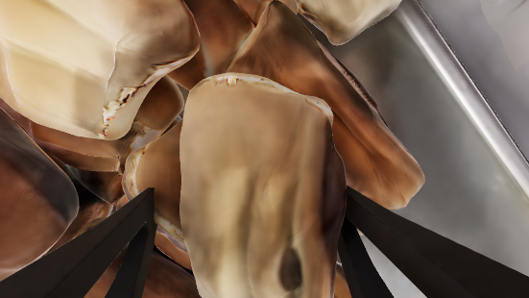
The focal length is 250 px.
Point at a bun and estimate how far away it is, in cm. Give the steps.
Pixel: (237, 163)
Edges: (180, 190), (345, 190)
Size in the image = 345 - 180 = 165 px
Physical size ≈ 6.0 cm
Depth = focal length · physical size / size in the image = 250 · 6.0 / 165 = 9.1 cm
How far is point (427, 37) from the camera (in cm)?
18.3
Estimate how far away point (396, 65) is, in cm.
18.9
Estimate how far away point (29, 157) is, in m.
0.121
